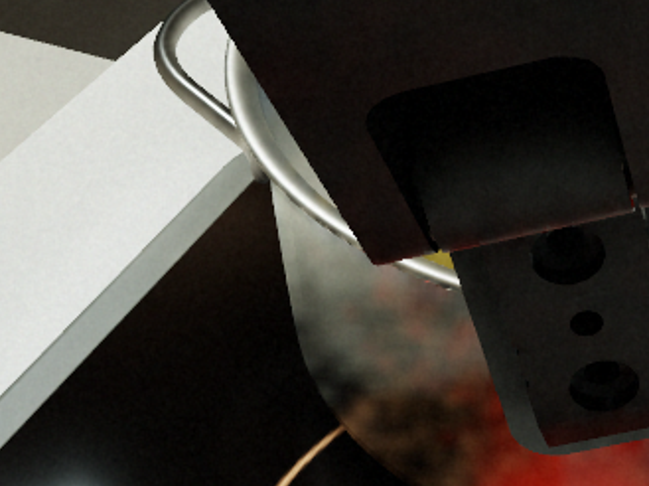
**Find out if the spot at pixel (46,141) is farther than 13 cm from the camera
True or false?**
true

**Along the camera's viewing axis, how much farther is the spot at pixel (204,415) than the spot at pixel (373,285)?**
4.5 cm

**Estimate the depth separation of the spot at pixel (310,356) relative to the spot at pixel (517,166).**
12.2 cm

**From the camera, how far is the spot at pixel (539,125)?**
11.1 cm

